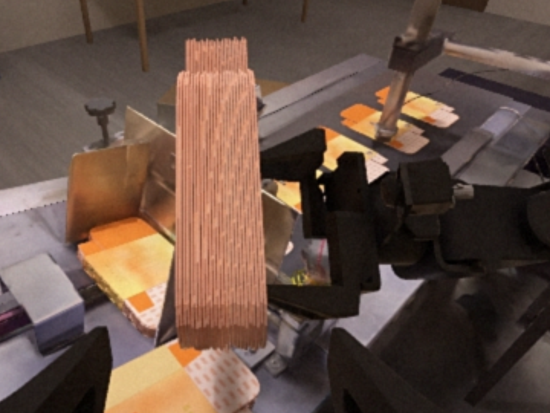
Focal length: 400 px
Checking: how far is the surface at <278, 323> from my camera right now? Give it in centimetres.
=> The distance between the lens and the surface at <278, 323> is 48.1 centimetres.
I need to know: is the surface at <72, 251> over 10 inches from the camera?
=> yes
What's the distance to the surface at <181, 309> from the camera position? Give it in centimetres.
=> The surface at <181, 309> sits 10.3 centimetres from the camera.
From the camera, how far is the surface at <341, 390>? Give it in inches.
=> In this image, the depth of the surface at <341, 390> is roughly 4.0 inches.
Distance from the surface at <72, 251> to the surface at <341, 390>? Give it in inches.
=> Measured point to point, the surface at <341, 390> and the surface at <72, 251> are 20.1 inches apart.
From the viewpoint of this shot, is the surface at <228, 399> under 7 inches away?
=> no
